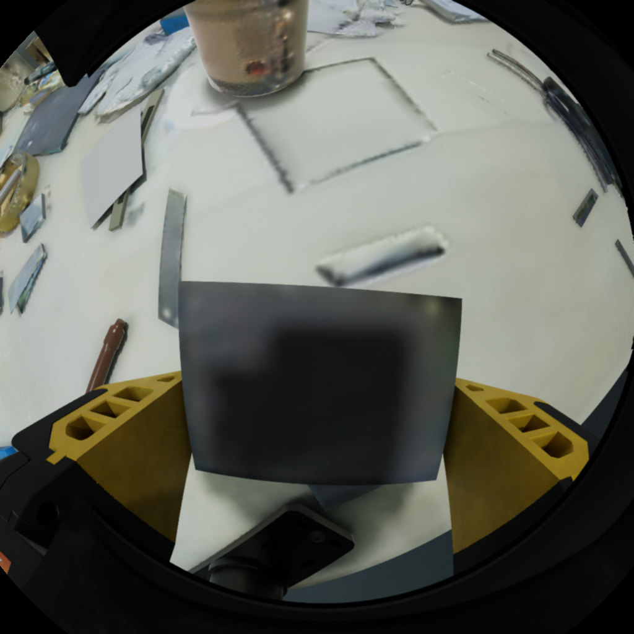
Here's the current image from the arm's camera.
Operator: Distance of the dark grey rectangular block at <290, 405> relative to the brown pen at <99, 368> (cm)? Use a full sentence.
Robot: The distance separating the brown pen at <99, 368> and the dark grey rectangular block at <290, 405> is roughly 16.1 centimeters.
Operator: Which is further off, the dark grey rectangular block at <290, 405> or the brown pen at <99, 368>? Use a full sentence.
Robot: Between the brown pen at <99, 368> and the dark grey rectangular block at <290, 405>, the one that lies farther from the camera is the brown pen.
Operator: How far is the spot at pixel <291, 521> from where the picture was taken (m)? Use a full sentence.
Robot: The camera sees the spot at pixel <291, 521> at a depth of 0.160 meters.
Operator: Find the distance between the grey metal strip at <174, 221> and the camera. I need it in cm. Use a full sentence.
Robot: Measured from the camera, the grey metal strip at <174, 221> is 16.3 centimeters away.
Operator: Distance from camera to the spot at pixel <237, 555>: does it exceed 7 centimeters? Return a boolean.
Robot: true
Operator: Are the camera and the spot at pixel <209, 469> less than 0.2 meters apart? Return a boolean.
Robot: true
